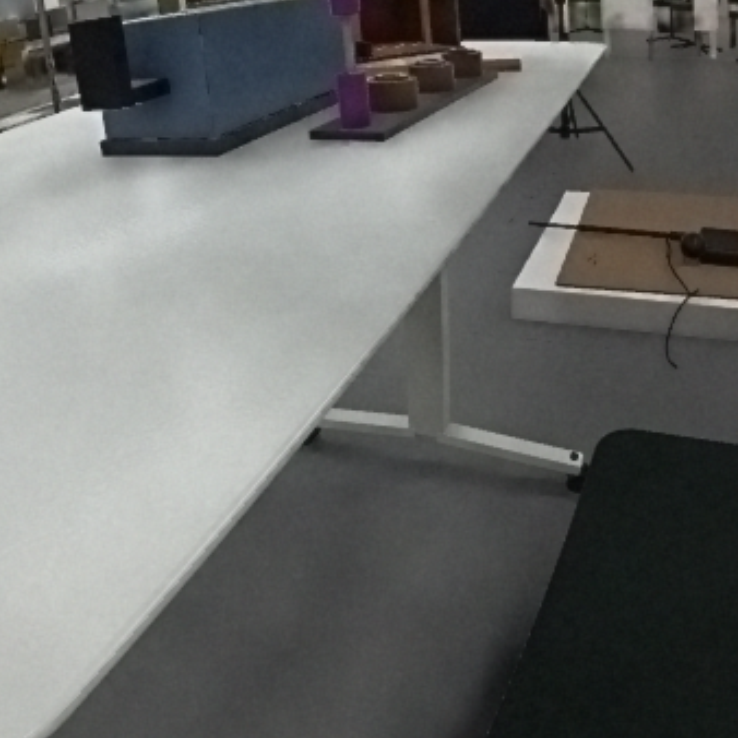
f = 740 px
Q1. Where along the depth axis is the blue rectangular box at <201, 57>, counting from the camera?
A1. approximately 46.5 cm

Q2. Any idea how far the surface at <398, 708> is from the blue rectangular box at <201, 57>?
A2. approximately 87.2 cm

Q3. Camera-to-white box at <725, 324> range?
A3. approximately 173.4 cm

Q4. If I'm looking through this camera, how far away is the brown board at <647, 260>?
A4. approximately 196.7 cm

